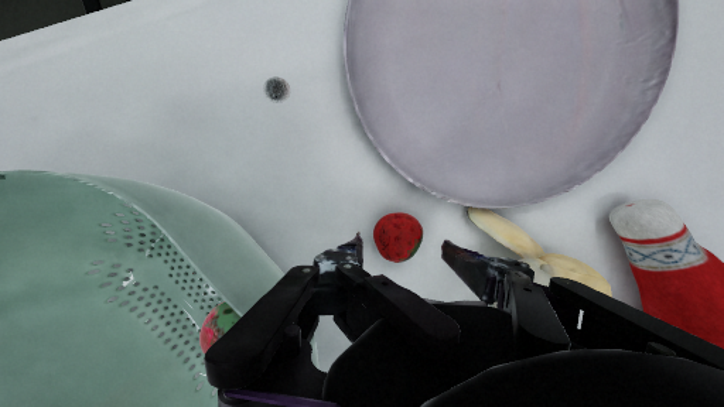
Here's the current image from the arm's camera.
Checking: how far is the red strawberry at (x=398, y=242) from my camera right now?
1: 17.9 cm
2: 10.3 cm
1

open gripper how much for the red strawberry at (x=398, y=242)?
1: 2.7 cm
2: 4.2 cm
2

